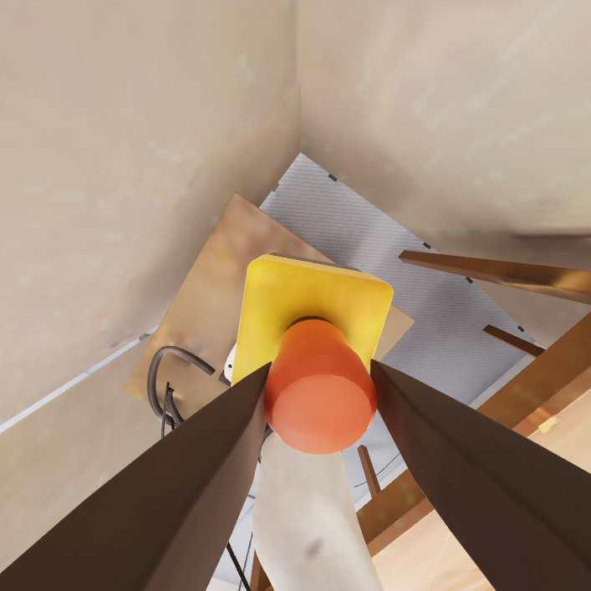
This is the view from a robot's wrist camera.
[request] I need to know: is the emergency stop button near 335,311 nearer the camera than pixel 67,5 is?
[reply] yes
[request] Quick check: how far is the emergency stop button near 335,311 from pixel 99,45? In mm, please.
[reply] approx. 278 millimeters
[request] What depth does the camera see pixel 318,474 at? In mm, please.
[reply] approx. 213 millimeters
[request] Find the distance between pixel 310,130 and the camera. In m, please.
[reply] approx. 0.584 meters
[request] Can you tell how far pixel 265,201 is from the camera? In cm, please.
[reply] approx. 85.7 centimeters
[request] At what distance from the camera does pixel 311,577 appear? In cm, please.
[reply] approx. 17.7 centimeters
